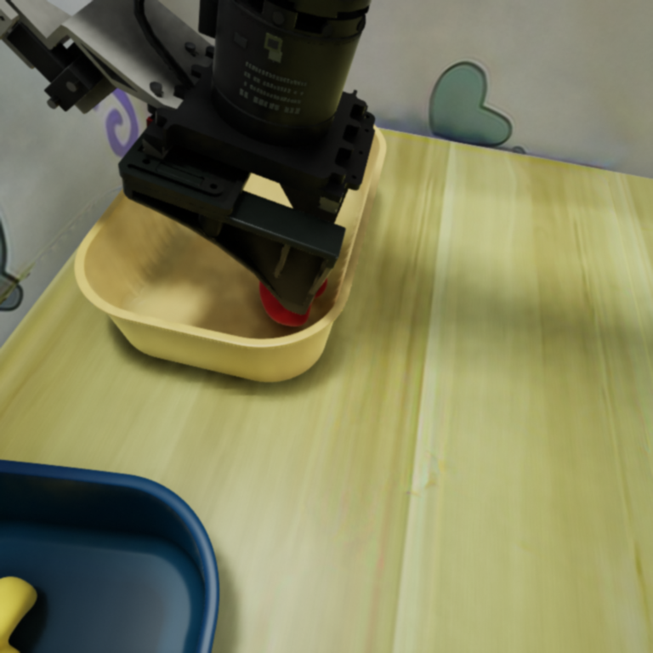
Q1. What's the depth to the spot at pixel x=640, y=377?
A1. Roughly 320 mm

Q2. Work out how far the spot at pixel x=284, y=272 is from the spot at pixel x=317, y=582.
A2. Roughly 160 mm

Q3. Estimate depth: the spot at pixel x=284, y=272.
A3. Roughly 254 mm

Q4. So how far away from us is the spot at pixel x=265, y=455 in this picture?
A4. Roughly 270 mm

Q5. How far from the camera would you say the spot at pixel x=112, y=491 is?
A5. Roughly 202 mm

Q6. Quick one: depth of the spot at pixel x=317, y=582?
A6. Roughly 234 mm

